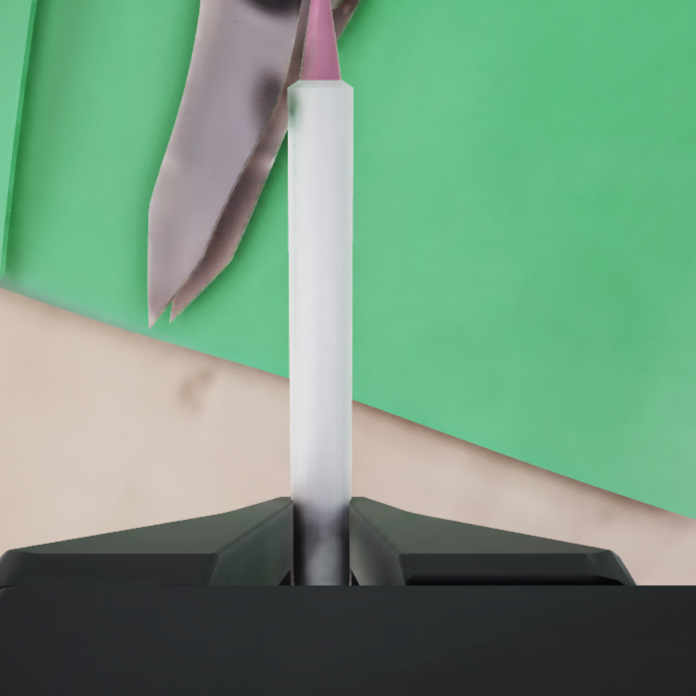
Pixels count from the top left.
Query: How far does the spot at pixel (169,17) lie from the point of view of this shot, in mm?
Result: 191 mm
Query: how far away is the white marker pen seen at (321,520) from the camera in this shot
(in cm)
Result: 13.9 cm
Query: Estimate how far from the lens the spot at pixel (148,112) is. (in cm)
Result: 20.1 cm
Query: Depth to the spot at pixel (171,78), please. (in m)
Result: 0.197 m
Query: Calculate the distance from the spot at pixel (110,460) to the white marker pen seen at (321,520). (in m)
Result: 0.131 m
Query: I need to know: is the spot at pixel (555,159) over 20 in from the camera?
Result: No
